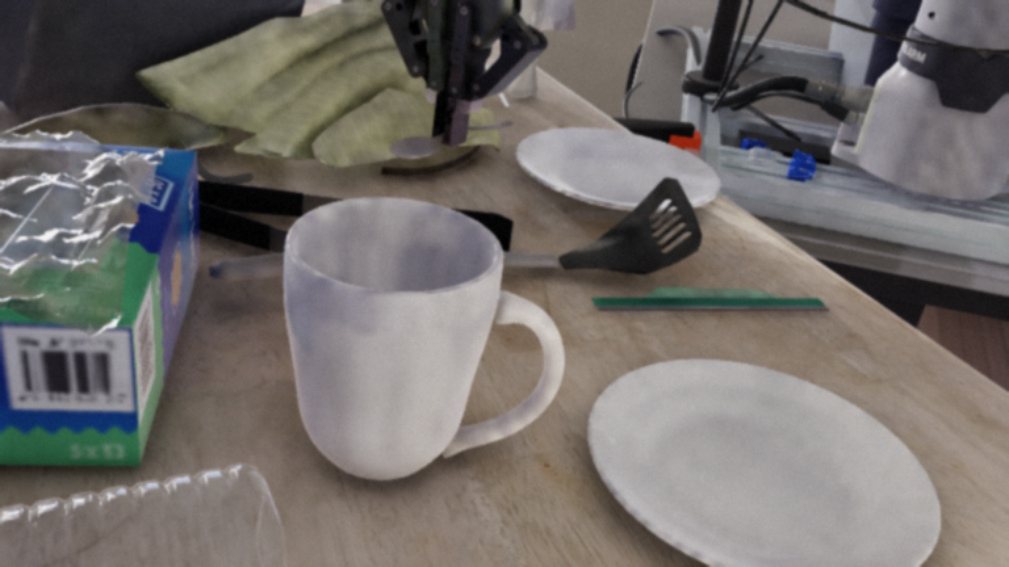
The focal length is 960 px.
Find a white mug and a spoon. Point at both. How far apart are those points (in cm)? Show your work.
White mug: pixel (398, 281), depth ≈ 47.5 cm
Spoon: pixel (415, 143), depth ≈ 69.2 cm
Offset in the image plane ≈ 10.1 cm
Depth offset = 69.2 - 47.5 = 21.7 cm
Total distance = √(offset in the image plane² + depth offset²) = √(10.1² + 21.7²) = 23.9 cm
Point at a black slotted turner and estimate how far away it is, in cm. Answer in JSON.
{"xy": [628, 250], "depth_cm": 64.9}
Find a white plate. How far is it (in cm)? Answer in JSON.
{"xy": [836, 499], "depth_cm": 47.2}
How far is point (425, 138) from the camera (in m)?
0.698
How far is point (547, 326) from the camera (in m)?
0.428
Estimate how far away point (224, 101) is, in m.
0.748
